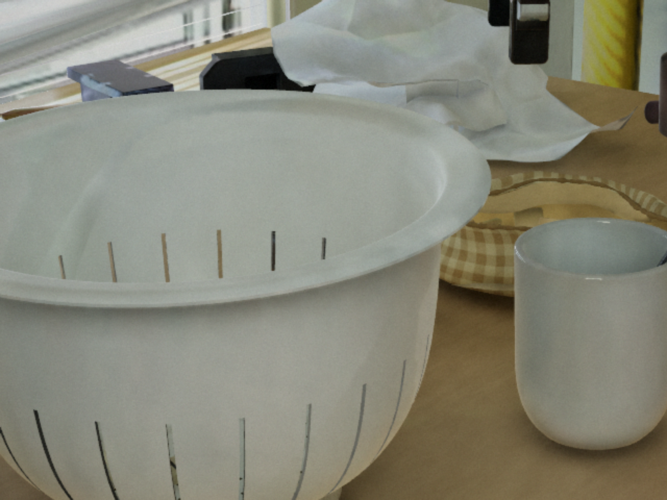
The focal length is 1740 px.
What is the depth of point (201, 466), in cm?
70.5
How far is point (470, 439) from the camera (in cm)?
87.5
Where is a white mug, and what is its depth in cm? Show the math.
Location: (611, 369)
Opposite edges: (599, 217), (599, 449)
Apparent span = 449 − 217 = 232 px
Real span ≈ 11.9 cm
Depth = focal length × real span / apparent span = 1740 × 11.9 / 232 = 89.2 cm
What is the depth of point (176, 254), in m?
0.898
